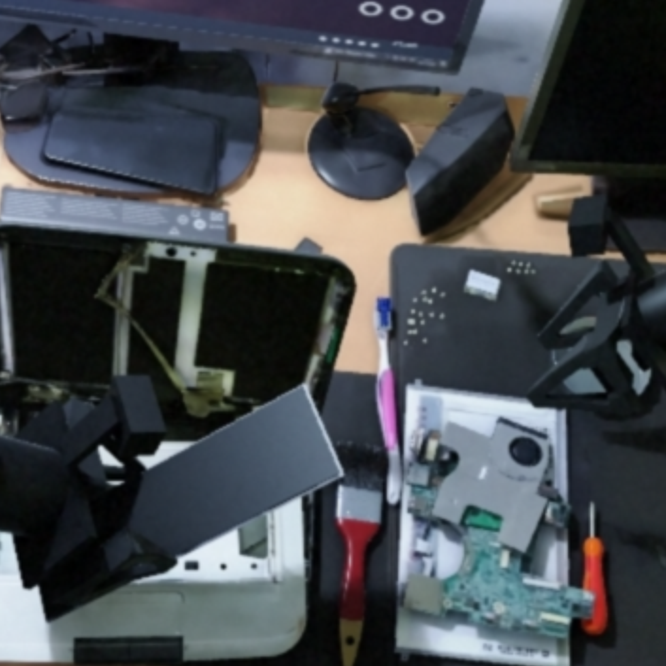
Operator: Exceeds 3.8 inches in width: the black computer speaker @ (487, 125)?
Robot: no
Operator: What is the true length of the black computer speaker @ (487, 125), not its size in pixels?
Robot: About 5.4 inches, I think.
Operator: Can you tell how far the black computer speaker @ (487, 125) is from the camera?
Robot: The camera is 37.8 inches from the black computer speaker @ (487, 125).
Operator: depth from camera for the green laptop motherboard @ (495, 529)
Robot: 34.3 inches.
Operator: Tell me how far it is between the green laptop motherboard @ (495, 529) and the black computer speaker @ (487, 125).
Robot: About 14.6 inches apart.
